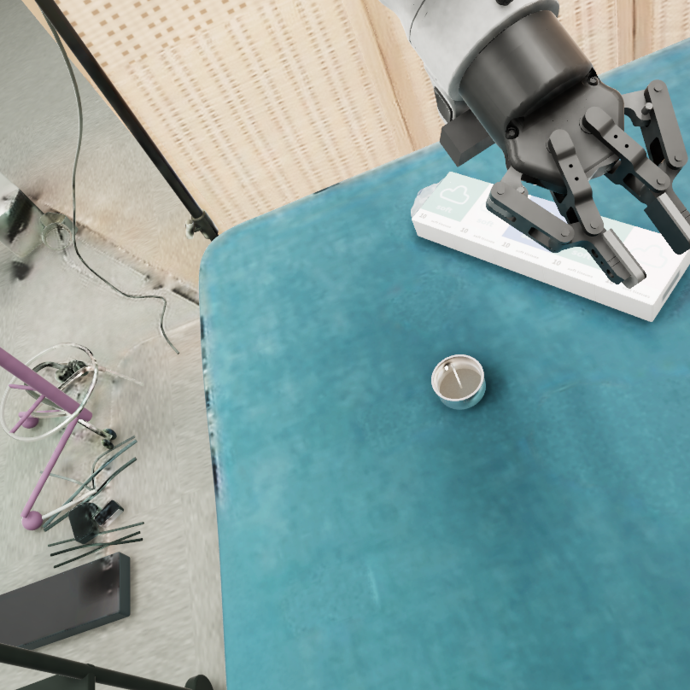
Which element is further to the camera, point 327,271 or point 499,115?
point 327,271

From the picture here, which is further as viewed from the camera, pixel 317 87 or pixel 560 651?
pixel 317 87

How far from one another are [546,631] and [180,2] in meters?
1.06

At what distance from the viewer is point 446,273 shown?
75.0 cm

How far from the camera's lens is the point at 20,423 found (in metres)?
1.56

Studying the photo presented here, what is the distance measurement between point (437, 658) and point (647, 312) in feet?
1.18

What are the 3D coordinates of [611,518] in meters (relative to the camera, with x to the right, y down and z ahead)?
(0.219, 0.143, 0.555)

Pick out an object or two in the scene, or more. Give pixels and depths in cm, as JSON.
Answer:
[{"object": "computer case", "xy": [88, 600], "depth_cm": 148.5}, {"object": "round silver metal container", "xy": [455, 383], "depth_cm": 66.4}]

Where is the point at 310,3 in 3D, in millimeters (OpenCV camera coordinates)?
(-58, -576, 1166)

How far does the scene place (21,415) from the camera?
6.020 feet

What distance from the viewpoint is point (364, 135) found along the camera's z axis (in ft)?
4.57

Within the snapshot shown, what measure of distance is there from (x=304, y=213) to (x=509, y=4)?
49.4 centimetres

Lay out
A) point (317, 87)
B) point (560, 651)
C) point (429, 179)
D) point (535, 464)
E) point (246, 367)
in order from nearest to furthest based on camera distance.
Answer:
1. point (560, 651)
2. point (535, 464)
3. point (246, 367)
4. point (429, 179)
5. point (317, 87)

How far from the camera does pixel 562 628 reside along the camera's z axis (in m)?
0.53

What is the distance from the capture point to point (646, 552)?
53.3 cm

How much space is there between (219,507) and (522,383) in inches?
12.75

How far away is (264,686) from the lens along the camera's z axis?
1.899ft

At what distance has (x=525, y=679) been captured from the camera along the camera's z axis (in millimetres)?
515
